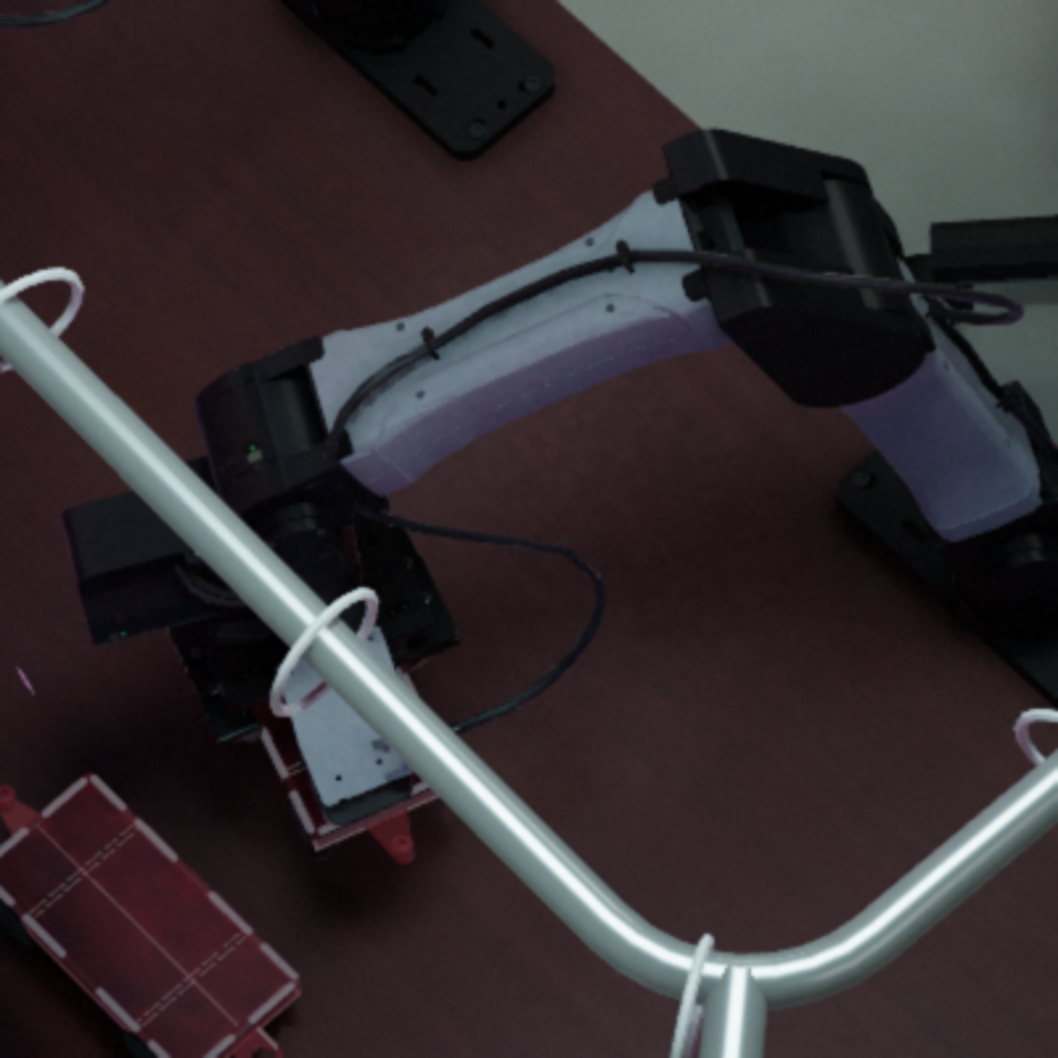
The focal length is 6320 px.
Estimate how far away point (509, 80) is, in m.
3.21
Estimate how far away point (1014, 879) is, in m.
3.01
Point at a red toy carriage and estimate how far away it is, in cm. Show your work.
Pixel: (218, 964)
Opposite edges: (79, 983), (190, 870)
Apparent span = sqrt((190 - 79)^2 + (983 - 870)^2) = 158 px
Real span ≈ 7.7 cm
Distance from the camera = focal length * real span / apparent span = 6320 * 7.7 / 158 = 308.0 cm
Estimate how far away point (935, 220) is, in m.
4.02
